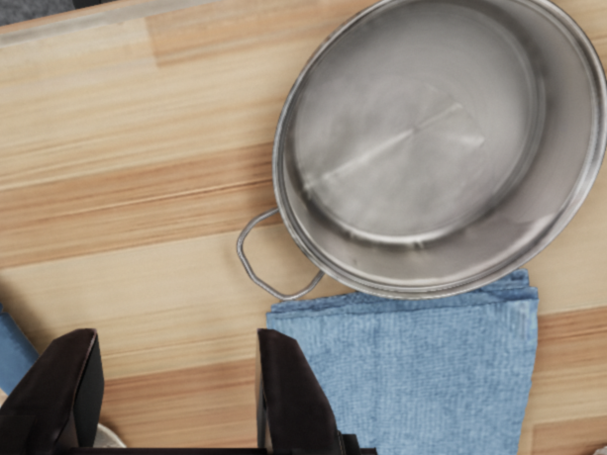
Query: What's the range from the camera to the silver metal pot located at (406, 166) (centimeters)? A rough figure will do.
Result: 21 centimeters
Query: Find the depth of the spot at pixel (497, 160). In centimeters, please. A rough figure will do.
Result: 22 centimeters
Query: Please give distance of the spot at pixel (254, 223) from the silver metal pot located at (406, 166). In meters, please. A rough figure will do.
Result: 0.06 meters
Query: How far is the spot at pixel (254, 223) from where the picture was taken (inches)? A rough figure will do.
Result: 8 inches
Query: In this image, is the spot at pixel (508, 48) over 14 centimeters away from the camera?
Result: yes
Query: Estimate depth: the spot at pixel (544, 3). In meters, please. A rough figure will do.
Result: 0.17 meters
